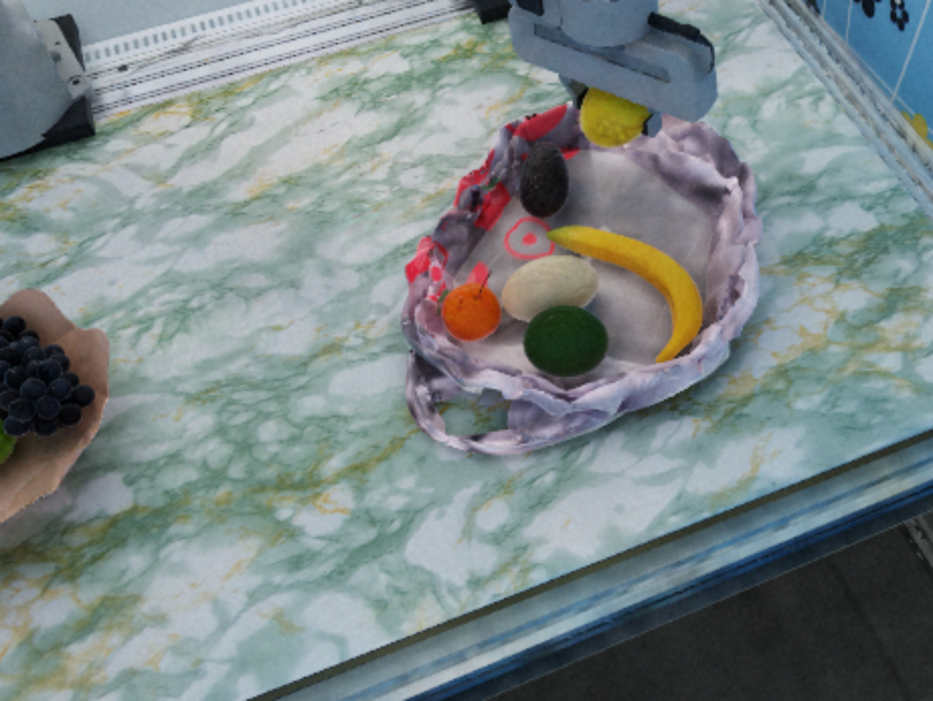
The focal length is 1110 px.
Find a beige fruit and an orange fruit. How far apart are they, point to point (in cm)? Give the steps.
Beige fruit: pixel (543, 292), depth ≈ 97.0 cm
Orange fruit: pixel (476, 315), depth ≈ 97.5 cm
Offset in the image plane ≈ 6.2 cm
Depth offset = 97.5 − 97.0 = 0.5 cm
Distance = √(offset in the image plane² + depth offset²) = √(6.2² + 0.5²) = 6.2 cm
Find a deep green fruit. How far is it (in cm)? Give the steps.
Position in the image: (577, 333)
Edge pixels: (522, 341), (608, 341)
Apparent size = 608 − 522 = 86 px
True size ≈ 7.4 cm
Distance = focal length × true size ÷ apparent size = 1110 × 7.4 ÷ 86 = 95.5 cm
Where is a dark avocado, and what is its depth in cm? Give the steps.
Position in the image: (547, 201)
Edge pixels: (520, 180), (570, 180)
Apparent size = 570 − 520 = 50 px
True size ≈ 4.9 cm
Distance = focal length × true size ÷ apparent size = 1110 × 4.9 ÷ 50 = 108.8 cm
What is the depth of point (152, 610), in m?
0.863
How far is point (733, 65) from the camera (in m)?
1.232
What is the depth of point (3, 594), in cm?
87.5
